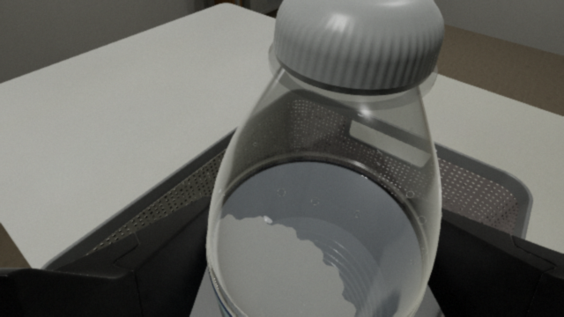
Prompt: Please report the distance between the lens and the surface at column 523, row 280.
Response: 6.1 cm, roughly.

Prompt: Who is nearer to the camera, the surface at column 105, row 208 or the surface at column 232, row 121?
Response: The surface at column 105, row 208 is nearer.

Prompt: which is nearer, the surface at column 176, row 29 or the surface at column 47, row 139
Response: The surface at column 47, row 139, it seems.

